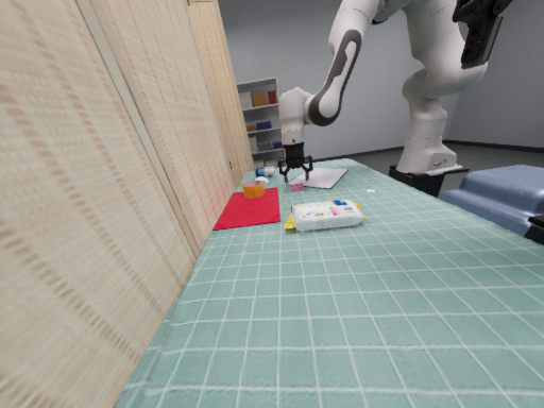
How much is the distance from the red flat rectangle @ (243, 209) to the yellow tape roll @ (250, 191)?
Roughly 109 mm in a straight line.
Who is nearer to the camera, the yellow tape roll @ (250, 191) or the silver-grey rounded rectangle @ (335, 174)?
Should be the yellow tape roll.
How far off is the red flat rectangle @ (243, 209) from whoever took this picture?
About 629 mm.
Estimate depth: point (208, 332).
Close to 263 mm.
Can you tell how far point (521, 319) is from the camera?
Depth: 221 mm.
